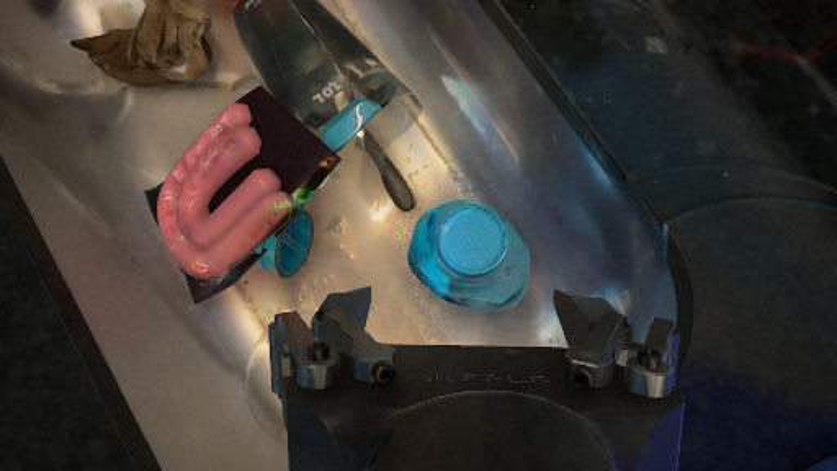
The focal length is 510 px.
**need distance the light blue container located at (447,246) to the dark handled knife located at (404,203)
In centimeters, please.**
11.1 centimeters

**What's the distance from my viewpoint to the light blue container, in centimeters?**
35.1 centimeters

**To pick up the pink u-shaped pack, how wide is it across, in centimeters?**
15.2 centimeters

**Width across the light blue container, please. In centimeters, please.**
9.9 centimeters

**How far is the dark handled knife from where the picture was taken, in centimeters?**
45.1 centimeters

